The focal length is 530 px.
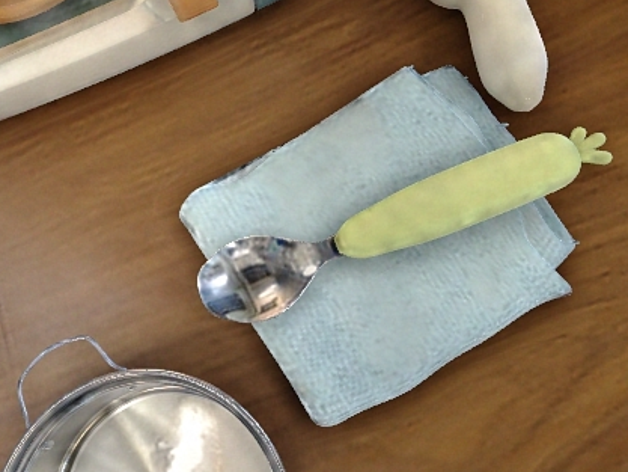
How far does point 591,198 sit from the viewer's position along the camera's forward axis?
20.2 cm

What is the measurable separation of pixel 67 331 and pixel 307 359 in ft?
0.323

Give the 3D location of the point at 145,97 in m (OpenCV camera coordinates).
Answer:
(-0.073, -0.060, 0.226)

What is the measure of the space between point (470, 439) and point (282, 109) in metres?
0.145

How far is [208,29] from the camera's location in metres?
0.223

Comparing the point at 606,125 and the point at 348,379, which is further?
the point at 606,125

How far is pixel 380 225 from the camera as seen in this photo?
181mm

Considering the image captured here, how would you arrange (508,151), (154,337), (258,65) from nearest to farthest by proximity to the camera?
(508,151) < (154,337) < (258,65)

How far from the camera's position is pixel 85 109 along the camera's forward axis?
227mm

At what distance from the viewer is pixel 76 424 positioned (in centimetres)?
18.4

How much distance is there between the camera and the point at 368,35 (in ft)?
0.737

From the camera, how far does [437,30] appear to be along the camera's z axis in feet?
0.731

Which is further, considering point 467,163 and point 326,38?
point 326,38

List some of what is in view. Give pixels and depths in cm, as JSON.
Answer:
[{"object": "mushroom", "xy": [502, 47], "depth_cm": 19.3}]

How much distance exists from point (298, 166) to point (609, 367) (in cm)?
13.1

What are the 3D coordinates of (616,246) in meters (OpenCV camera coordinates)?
(0.110, 0.004, 0.198)

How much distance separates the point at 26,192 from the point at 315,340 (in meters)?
0.140

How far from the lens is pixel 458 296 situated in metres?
0.186
